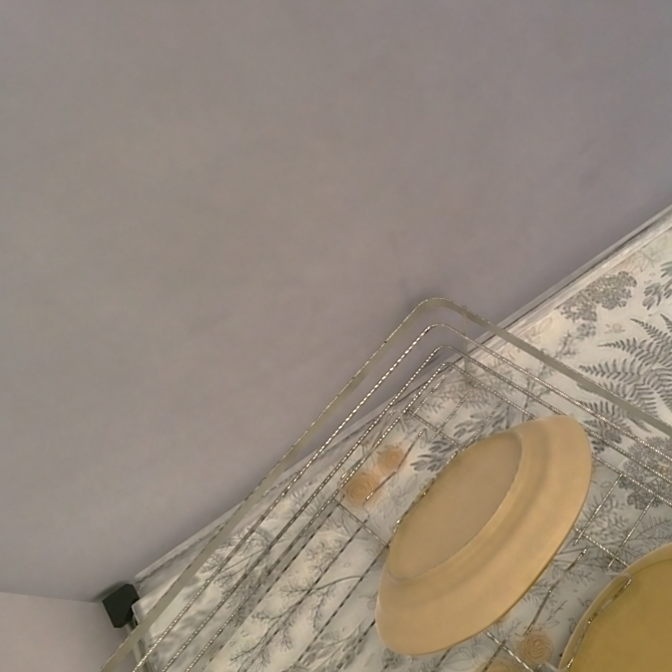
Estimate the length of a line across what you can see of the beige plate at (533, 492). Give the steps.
Real size ≈ 19.5 cm
Opposite edges: (387, 647), (577, 421)
Size in pixels = √((577 − 387)² + (647 − 421)²) = 295 px
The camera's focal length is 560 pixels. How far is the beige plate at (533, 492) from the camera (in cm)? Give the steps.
Depth = focal length × real size / size in pixels = 560 × 19.5 / 295 = 37.0 cm
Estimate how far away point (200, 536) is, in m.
0.570
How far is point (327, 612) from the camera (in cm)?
49.6
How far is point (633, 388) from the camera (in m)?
0.526
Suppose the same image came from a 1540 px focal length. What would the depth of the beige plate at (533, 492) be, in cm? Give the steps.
Depth = focal length × real size / size in pixels = 1540 × 19.5 / 295 = 101.8 cm
